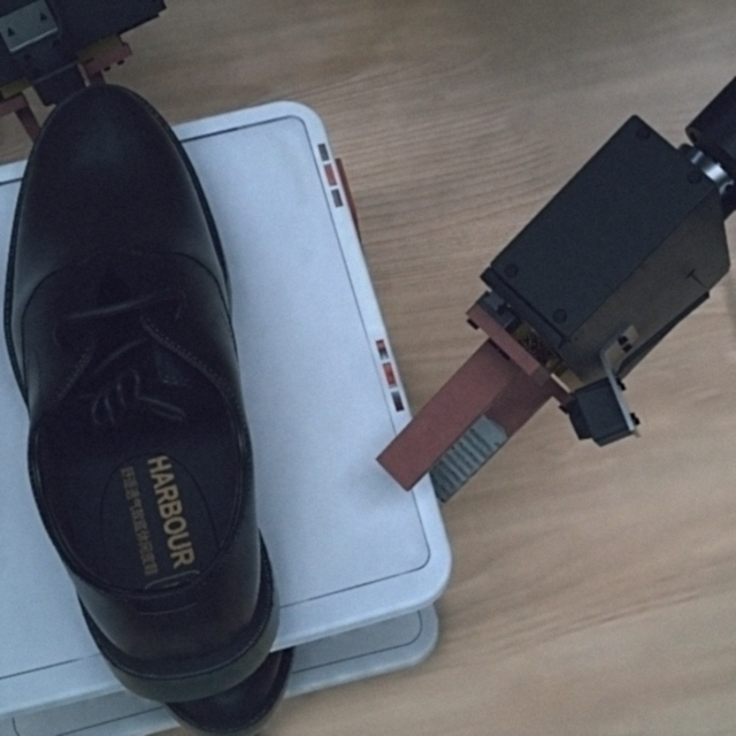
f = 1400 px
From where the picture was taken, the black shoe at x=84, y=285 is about 21 inches away.
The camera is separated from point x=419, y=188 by 34 inches.
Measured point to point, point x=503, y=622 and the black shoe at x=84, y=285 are 13 inches apart.
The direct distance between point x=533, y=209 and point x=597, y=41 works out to 5 inches.
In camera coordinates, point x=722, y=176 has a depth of 23 inches.
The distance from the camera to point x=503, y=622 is 30 inches.
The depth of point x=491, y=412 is 25 inches.
